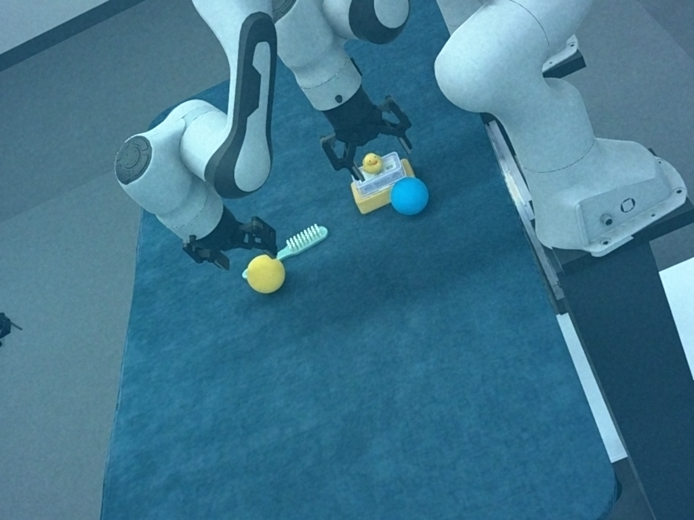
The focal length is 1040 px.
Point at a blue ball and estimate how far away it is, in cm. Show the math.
Location: (409, 203)
Edges: (390, 195), (428, 195)
Span in the image = 428 - 390 = 38 px
Actual span ≈ 6.3 cm
Depth = focal length × actual span / span in the image = 1040 × 6.3 / 38 = 172.4 cm
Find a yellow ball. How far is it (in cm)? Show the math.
Location: (272, 271)
Edges: (247, 268), (283, 280)
Span in the image = √((283 - 247)² + (280 - 268)²) = 38 px
Actual span ≈ 6.4 cm
Depth = focal length × actual span / span in the image = 1040 × 6.4 / 38 = 175.2 cm
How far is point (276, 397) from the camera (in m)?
1.578
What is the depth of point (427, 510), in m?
1.308
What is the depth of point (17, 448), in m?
3.018
